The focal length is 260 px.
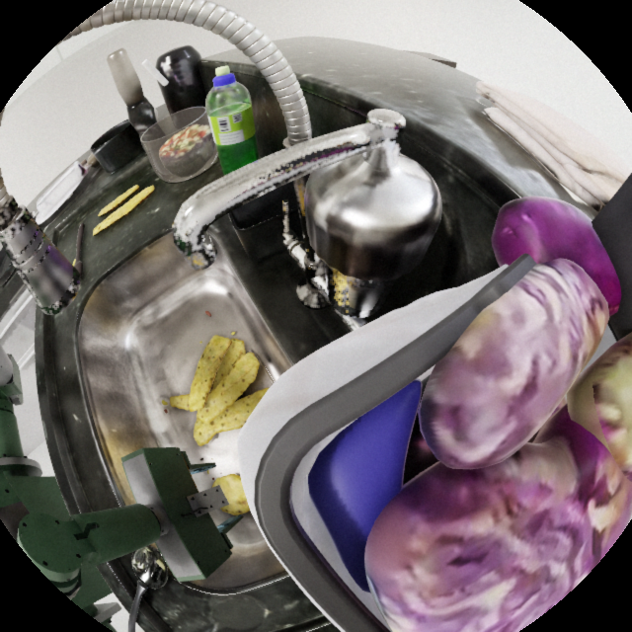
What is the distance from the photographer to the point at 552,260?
0.210 feet

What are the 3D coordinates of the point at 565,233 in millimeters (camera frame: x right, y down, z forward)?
(94, -31, 62)

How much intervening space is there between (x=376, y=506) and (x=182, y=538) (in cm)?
24.2

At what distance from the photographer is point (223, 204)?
7.8cm

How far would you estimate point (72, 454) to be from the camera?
22.8cm

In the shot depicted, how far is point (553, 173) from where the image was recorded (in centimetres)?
11.2

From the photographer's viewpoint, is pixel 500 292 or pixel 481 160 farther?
pixel 481 160

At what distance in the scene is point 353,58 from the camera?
0.233 metres

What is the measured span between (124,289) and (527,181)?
0.598m

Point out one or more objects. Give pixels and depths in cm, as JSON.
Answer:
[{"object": "chrome fixture", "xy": [357, 202], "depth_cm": 11.1}, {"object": "green dish soap bottle", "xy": [229, 130], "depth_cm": 25.5}, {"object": "glossy black container", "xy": [179, 85], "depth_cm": 39.8}]

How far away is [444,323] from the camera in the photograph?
6.8cm

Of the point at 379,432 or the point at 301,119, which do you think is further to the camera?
the point at 301,119

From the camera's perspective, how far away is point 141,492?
18.3 cm

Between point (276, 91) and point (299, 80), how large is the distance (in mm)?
166

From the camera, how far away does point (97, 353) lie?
0.360 m

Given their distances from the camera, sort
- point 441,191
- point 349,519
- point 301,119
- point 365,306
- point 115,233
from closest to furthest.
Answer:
point 349,519 < point 301,119 < point 441,191 < point 365,306 < point 115,233

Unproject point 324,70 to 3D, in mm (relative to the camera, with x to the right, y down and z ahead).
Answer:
(9, -273, 196)

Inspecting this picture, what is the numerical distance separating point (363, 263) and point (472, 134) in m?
0.134
